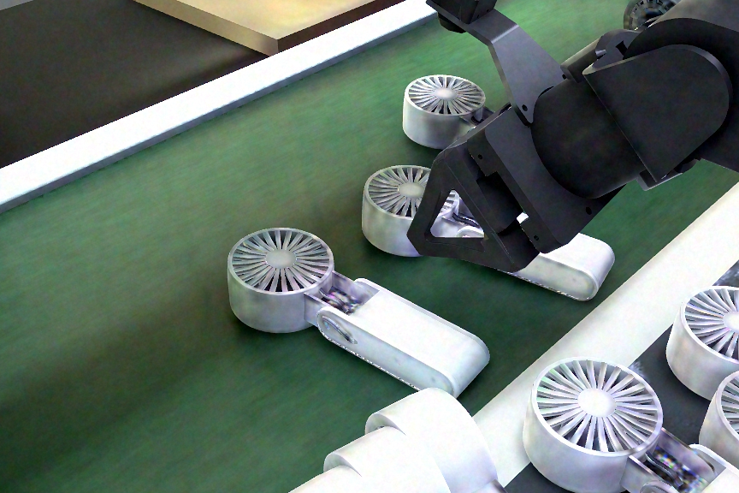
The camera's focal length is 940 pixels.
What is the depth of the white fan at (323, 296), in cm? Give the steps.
Physical size ≈ 17.3 cm
Opposite edges: (227, 260), (489, 359)
Size in pixels = sqrt((489 - 227)^2 + (359 - 260)^2) = 280 px
Distance = focal length * physical size / size in pixels = 940 * 17.3 / 280 = 58.1 cm
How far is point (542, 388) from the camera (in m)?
0.48
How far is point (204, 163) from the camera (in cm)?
76.3
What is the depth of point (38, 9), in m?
1.09
